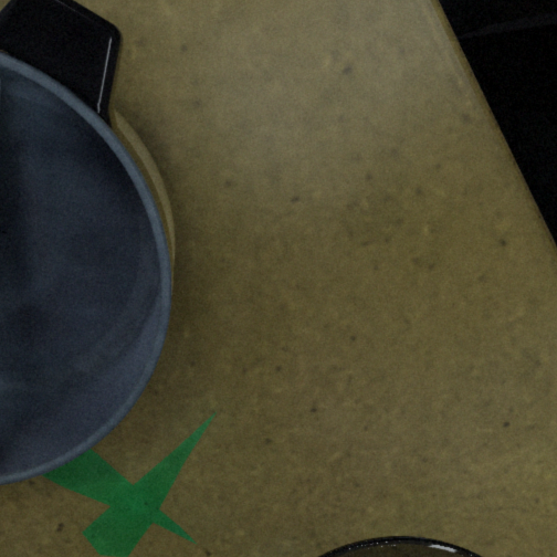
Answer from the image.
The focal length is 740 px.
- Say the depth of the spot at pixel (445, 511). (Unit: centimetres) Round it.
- ~29 cm
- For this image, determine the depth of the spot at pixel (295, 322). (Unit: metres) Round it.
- ~0.27 m
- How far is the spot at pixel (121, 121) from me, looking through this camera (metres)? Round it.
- ~0.23 m
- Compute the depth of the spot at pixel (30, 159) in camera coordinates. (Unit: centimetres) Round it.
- ~24 cm
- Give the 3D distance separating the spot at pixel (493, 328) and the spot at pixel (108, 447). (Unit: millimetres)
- ~149 mm
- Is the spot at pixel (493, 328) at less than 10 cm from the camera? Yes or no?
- No
